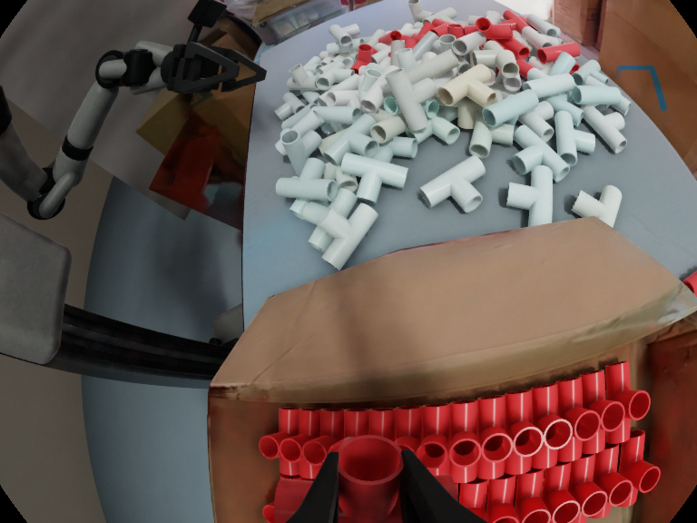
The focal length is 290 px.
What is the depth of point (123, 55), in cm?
24.2
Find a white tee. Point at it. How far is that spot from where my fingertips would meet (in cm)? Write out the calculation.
Where the fingertips would meet: at (369, 460), depth ≈ 8.4 cm
White tee: at (355, 165), depth ≈ 30.1 cm
Forward = object depth - fingertip depth = 30.1 - 8.4 = 21.7 cm
Right of the fingertips ≈ 0.0 cm
Down from the fingertips ≈ -17.6 cm
Total distance = √(forward² + right² + down²) = √(21.7² + 0.0² + (-17.6)²) = 27.9 cm
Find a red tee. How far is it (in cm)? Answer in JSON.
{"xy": [491, 409], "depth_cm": 18.0}
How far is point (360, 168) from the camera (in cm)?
30.1
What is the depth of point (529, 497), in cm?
13.7
